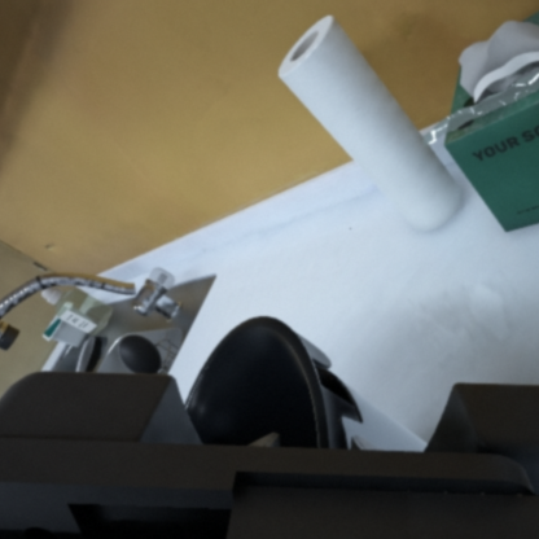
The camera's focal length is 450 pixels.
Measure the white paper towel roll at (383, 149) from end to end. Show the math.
Physical size ≈ 22.3 cm
Edges: (300, 38), (440, 225)
Size in pixels = √((440 - 300)² + (225 - 38)²) = 234 px
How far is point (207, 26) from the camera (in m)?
0.487
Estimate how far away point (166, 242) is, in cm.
101.6
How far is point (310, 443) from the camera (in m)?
0.322
